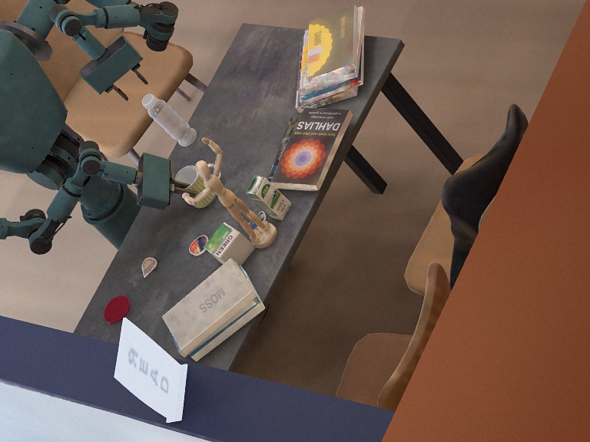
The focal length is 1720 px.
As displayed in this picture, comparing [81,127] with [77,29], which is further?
[81,127]

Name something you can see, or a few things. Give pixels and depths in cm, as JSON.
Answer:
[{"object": "yellow sun book", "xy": [332, 44], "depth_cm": 454.5}, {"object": "sign", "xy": [134, 363], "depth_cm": 357.9}, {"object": "pale book", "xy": [224, 298], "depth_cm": 429.5}, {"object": "dark flower book", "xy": [300, 165], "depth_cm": 445.2}]

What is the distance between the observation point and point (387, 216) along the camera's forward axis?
5.32 metres

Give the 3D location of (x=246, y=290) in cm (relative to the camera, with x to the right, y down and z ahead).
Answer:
(-12.1, 17.2, 426.7)

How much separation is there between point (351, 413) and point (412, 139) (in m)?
2.14

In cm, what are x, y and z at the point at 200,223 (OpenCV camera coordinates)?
(-25.4, 0.7, 461.3)

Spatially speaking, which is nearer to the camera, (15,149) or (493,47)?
(15,149)

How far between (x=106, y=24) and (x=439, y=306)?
4.139 ft

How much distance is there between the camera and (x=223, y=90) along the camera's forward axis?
4863mm

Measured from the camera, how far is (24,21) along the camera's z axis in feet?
15.33

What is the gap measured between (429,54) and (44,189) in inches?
62.30

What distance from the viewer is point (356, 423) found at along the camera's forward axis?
3399 mm

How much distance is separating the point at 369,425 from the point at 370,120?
7.643ft

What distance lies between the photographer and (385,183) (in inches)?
211.78

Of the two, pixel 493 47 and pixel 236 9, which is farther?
pixel 236 9

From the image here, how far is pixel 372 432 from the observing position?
3.37 m

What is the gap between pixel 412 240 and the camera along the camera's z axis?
5207 millimetres

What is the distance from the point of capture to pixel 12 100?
15.042 ft
